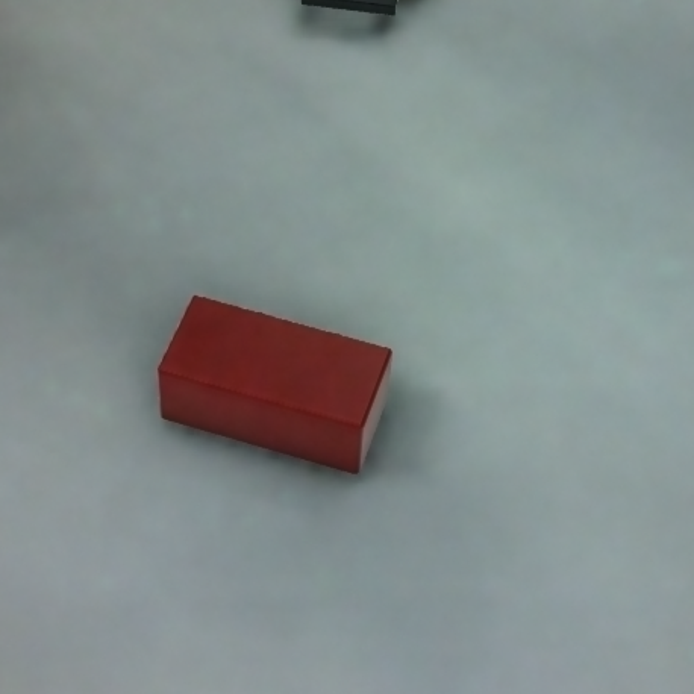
When the point at (35, 85) and the brick seen at (300, 372) are compared by camera distance, the farther is the point at (35, 85).
When the point at (452, 497) and the point at (32, 28) are compared by camera distance, the farther is the point at (32, 28).
When the point at (285, 681) and the point at (182, 75) are compared by camera distance, the farther is the point at (182, 75).
The depth of the point at (681, 14) is thirty-nine centimetres.
The depth of the point at (249, 78) is thirty-seven centimetres.
distance from the brick seen at (300, 372) to the point at (249, 78) is roughly ten centimetres
The estimated distance from the point at (182, 75) to the point at (681, 14) is twelve centimetres.
